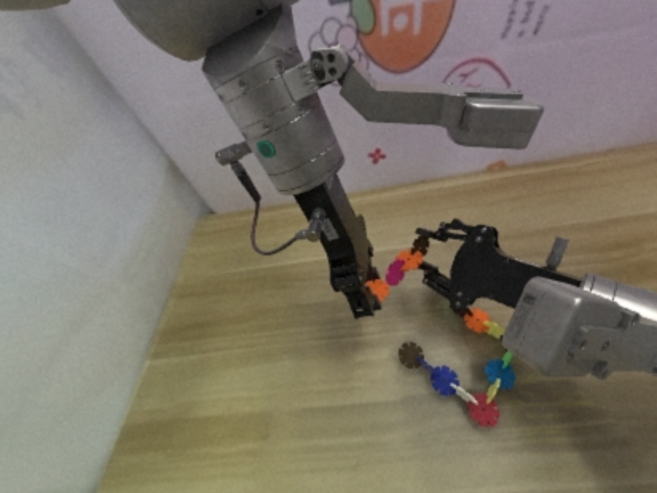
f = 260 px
Of the spot at pixel x=324, y=198 and the blue snowflake block near x=450, y=375, the shallower in depth is the spot at pixel x=324, y=198.
The z-distance from the camera to the spot at pixel x=297, y=161 is 164 mm.
Judging by eye, the red snowflake block near x=495, y=412 is 284 mm from the camera.
The estimated depth of the spot at pixel x=595, y=350 from the camera is 116 mm.
Measured in 3D, the distance from the blue snowflake block near x=450, y=375 to the red snowflake block near x=495, y=412 is 54 mm.
